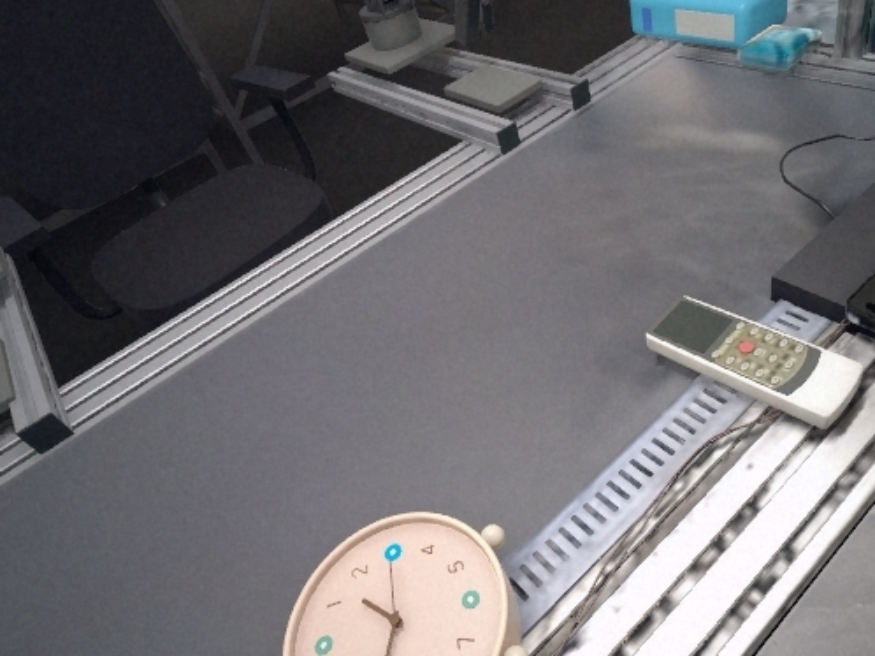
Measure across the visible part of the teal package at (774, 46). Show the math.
Real size ≈ 7.6 cm
Edge pixels: (745, 43), (811, 51)
Size in the image = √((811 − 745)² + (51 − 43)²) = 66 px
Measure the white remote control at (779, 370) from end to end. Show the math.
Real size ≈ 13.8 cm
Edge pixels: (656, 321), (850, 399)
Size in the image = √((850 − 656)² + (399 − 321)²) = 209 px
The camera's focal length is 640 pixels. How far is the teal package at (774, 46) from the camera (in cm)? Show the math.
Depth = focal length × real size / size in the image = 640 × 7.6 / 66 = 73.7 cm
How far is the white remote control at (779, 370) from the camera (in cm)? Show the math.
Depth = focal length × real size / size in the image = 640 × 13.8 / 209 = 42.3 cm
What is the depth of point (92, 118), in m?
1.39
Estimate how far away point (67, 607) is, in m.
0.44
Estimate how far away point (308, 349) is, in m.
0.59
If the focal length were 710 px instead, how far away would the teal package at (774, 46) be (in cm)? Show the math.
Depth = focal length × real size / size in the image = 710 × 7.6 / 66 = 81.8 cm
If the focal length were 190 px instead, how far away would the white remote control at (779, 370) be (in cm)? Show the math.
Depth = focal length × real size / size in the image = 190 × 13.8 / 209 = 12.5 cm
